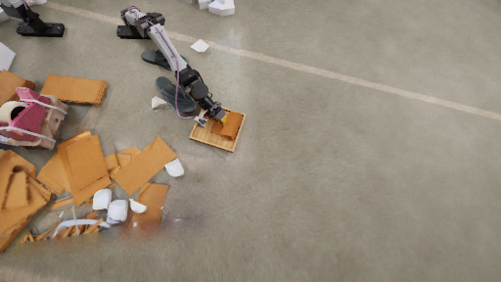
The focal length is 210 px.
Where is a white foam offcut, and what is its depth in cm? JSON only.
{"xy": [215, 8], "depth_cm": 120.9}
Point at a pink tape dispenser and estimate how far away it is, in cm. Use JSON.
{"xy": [45, 112], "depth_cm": 87.5}
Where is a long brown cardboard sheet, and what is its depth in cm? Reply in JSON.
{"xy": [78, 88], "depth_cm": 97.6}
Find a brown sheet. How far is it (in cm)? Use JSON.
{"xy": [56, 170], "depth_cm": 86.8}
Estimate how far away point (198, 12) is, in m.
1.236
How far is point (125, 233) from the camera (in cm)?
82.4
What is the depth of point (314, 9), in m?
1.352
